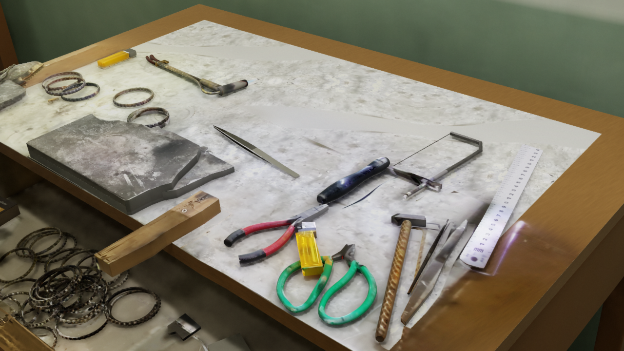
closer one? the spot at (421, 176) / the steel files at pixel (443, 254)
Answer: The steel files at pixel (443, 254)
How far away does the metal ruler at pixel (504, 209) sit from the point where this was shot? A rough figure will do.
Answer: 33 in
Give the depth of the spot at (376, 35) relative to the camera. A rough figure will do.
Answer: 52 in
From this vantage point, how far off is the grey block at pixel (95, 155)? A rough figure will do.
Answer: 38 in
